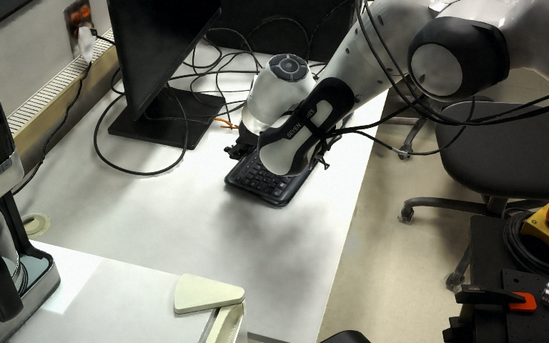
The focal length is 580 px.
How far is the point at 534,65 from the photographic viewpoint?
0.67 m

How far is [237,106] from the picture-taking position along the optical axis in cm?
159.5

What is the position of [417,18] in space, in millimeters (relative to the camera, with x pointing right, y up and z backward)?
(184, 198, -755)

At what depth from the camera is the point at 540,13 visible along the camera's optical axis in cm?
63.0

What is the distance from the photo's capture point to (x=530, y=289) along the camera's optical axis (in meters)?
0.95

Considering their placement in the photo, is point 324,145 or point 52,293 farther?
point 324,145

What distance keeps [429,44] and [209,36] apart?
4.240 feet

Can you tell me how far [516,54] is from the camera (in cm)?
66.7

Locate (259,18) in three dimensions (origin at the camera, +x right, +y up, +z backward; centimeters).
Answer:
(-4.5, 47.0, -178.9)

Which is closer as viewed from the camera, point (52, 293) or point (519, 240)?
point (52, 293)

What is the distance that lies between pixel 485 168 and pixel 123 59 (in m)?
1.16

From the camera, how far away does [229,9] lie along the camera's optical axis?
1.80 m

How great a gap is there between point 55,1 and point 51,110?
272 millimetres

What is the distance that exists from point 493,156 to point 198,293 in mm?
1238

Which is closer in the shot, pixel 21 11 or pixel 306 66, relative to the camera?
pixel 306 66

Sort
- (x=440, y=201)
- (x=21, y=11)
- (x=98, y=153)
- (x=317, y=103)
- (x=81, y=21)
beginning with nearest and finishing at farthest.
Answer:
(x=317, y=103), (x=21, y=11), (x=98, y=153), (x=81, y=21), (x=440, y=201)

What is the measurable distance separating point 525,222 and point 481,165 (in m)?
0.84

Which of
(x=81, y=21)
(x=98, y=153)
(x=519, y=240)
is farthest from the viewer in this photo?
(x=81, y=21)

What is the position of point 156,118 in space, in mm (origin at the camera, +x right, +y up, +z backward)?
(-312, 141, -1549)

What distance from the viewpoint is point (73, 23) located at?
1.49m

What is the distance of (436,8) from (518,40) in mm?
130

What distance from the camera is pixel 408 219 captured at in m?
2.25

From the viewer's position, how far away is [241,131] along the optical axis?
1.19 metres
